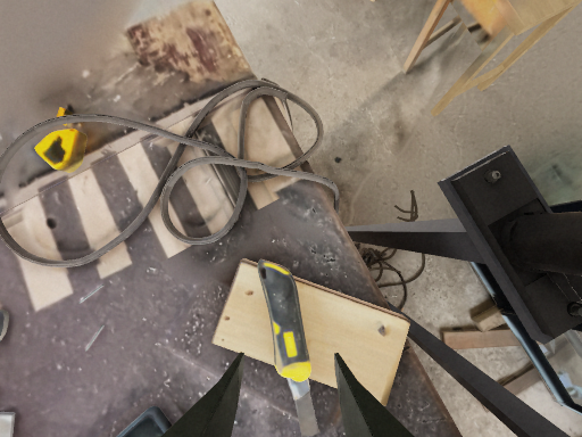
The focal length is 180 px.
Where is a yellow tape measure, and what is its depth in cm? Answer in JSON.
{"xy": [63, 155], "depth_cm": 23.5}
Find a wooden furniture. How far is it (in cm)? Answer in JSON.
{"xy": [490, 17], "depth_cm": 74.4}
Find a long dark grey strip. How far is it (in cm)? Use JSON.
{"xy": [43, 262], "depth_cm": 23.7}
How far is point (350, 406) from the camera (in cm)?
9.5
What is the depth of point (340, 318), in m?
0.222
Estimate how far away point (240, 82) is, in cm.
25.1
